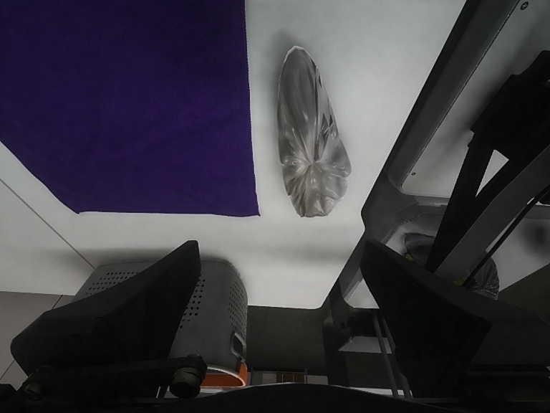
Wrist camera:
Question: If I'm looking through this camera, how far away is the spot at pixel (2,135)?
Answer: approximately 27.5 centimeters

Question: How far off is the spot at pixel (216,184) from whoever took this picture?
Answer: approximately 32.2 centimeters

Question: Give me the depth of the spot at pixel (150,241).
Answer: approximately 44.0 centimeters

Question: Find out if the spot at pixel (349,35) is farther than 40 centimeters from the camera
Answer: no

